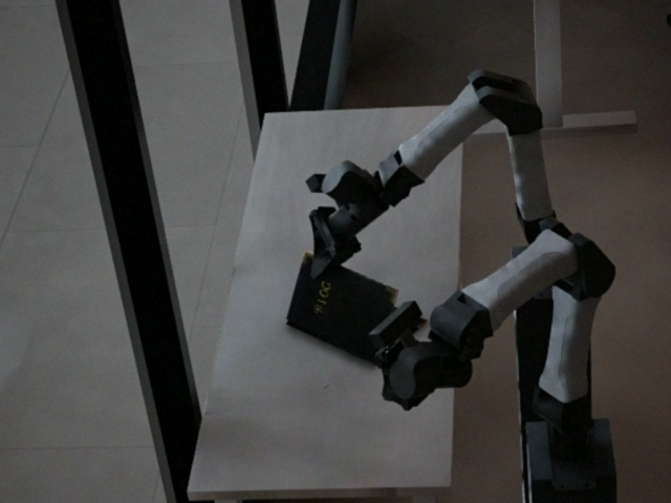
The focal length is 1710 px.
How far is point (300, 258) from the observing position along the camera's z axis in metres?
3.408

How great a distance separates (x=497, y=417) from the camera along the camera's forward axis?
406.3 cm

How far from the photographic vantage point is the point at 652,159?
4.855m

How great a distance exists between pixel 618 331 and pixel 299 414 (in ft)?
4.781

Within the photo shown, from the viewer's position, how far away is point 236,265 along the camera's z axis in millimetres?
3410

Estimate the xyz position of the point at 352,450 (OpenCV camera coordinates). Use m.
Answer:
(0.030, 0.344, 2.950)

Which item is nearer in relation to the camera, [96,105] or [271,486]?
[96,105]

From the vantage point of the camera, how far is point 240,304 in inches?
130.24

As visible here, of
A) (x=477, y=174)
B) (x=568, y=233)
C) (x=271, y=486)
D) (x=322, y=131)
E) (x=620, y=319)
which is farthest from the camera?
(x=477, y=174)

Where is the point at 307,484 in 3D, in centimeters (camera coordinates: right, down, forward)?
(-4.7, 39.6, 289.3)

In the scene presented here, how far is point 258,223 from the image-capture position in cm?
351.8

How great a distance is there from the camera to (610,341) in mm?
4244

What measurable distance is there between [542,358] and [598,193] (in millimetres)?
1538

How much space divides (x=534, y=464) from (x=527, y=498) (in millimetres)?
716

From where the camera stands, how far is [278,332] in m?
3.227

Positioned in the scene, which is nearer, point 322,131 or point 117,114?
point 117,114

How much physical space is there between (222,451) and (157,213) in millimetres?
450

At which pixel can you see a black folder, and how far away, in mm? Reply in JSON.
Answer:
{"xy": [348, 292], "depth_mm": 3132}
